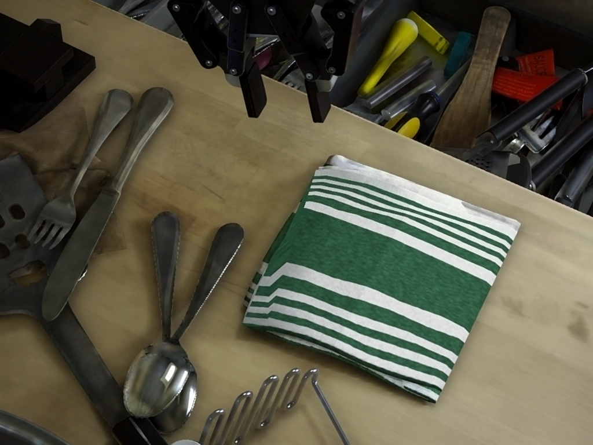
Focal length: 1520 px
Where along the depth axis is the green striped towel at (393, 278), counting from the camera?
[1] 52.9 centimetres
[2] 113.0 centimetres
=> 2
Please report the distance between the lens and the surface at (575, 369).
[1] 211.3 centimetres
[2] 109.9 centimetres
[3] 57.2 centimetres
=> 2
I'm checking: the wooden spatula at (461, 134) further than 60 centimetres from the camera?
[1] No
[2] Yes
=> 2
